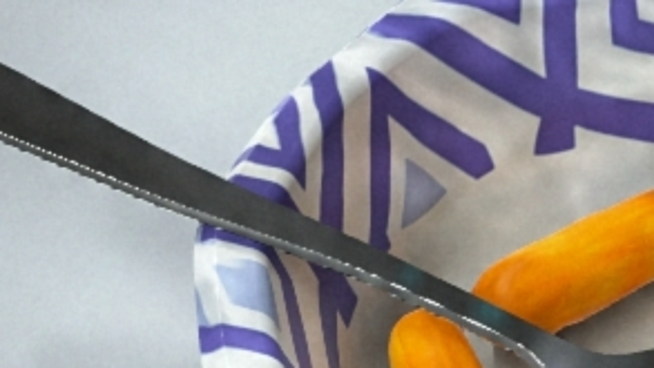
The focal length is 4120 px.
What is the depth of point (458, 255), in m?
0.683
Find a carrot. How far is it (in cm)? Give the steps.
Location: (561, 297)
Endpoints: (586, 216), (625, 296)
Apparent size = √((625 − 586)² + (296 − 216)²) = 89 px
True size ≈ 1.4 cm
Distance from the camera = focal length × true size ÷ apparent size = 4120 × 1.4 ÷ 89 = 64.8 cm
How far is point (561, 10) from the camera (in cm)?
68.2
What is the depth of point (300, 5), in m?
0.730
